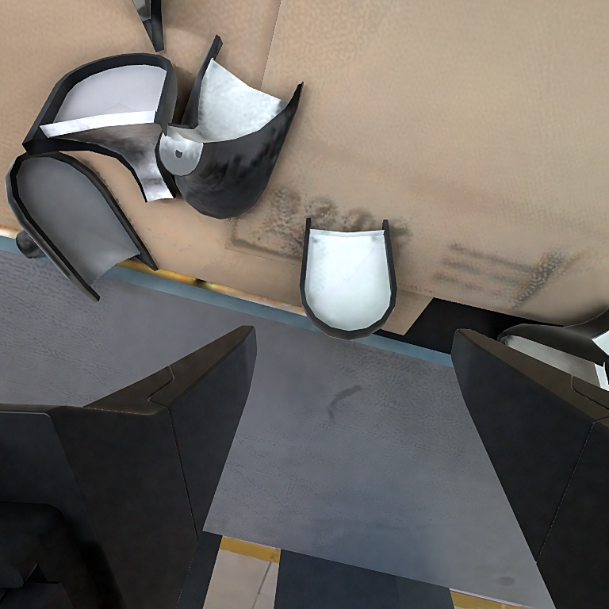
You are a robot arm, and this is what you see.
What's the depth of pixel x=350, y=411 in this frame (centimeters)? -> 20.6 centimetres
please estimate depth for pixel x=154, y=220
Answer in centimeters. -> 17.7 centimetres
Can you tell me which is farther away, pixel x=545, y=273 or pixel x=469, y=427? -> pixel x=469, y=427
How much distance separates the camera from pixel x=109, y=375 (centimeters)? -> 20.6 centimetres
